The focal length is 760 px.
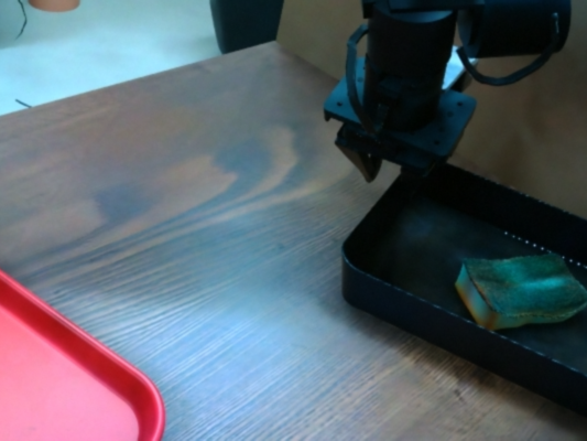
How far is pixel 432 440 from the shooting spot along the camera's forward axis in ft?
1.623

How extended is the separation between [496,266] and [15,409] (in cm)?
36.4

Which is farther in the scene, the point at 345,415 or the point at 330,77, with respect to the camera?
the point at 330,77

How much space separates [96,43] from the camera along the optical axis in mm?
2434

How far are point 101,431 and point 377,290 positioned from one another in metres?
0.213

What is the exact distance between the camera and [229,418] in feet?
1.594

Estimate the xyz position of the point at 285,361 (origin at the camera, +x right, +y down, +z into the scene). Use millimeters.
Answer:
(-5, 98, 530)

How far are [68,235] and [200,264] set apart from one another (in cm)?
10.6

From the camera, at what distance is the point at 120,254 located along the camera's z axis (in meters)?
0.591

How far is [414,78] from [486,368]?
214 millimetres

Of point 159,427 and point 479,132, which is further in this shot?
point 479,132

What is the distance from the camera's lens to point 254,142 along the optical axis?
0.744 meters

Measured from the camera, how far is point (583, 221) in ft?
2.112

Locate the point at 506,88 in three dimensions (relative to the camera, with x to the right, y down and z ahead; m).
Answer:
(0.203, -0.126, 0.719)

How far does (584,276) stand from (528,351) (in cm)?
16.8

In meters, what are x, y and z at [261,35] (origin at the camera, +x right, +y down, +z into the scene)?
(-0.091, -0.526, 2.163)

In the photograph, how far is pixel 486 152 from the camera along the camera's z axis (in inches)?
29.94

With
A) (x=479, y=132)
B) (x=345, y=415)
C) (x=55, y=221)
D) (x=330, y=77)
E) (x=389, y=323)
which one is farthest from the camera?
(x=330, y=77)

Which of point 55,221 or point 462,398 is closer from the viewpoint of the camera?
point 462,398

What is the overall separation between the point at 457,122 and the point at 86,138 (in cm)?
34.8

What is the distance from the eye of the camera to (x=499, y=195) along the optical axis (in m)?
0.669

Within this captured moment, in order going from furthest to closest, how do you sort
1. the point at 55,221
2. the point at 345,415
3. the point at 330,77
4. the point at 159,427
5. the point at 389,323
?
the point at 330,77
the point at 55,221
the point at 389,323
the point at 345,415
the point at 159,427

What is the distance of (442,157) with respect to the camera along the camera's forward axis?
1.776 ft
